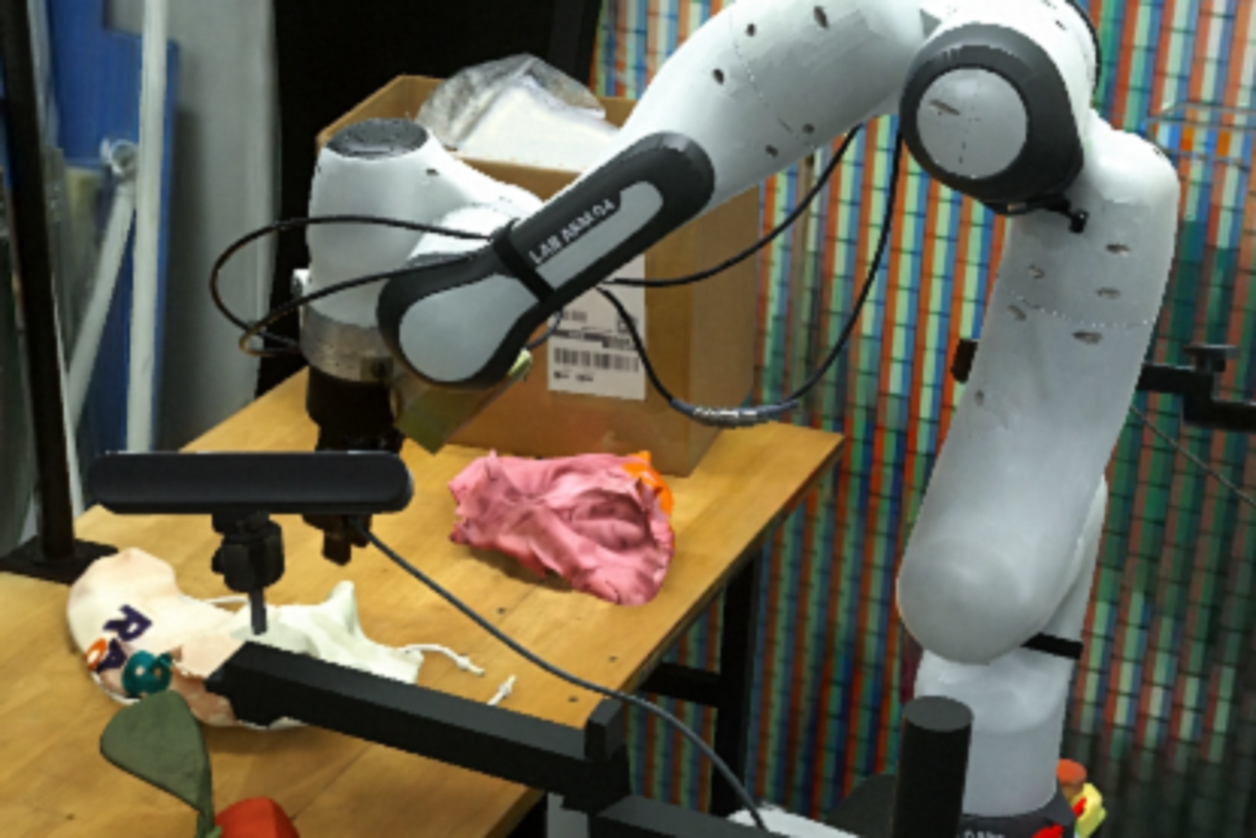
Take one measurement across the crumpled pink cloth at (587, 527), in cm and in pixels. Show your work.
Actual size ≈ 20.3 cm
Edges: (453, 527), (671, 527)
Apparent size = 671 - 453 = 218 px
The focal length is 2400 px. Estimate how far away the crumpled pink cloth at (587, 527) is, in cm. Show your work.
Distance from the camera = focal length * actual size / apparent size = 2400 * 20.3 / 218 = 223.5 cm
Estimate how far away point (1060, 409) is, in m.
1.575
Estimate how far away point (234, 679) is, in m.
1.322
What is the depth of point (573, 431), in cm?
243.4
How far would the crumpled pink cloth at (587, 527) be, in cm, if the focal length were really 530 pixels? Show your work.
Distance from the camera = focal length * actual size / apparent size = 530 * 20.3 / 218 = 49.4 cm
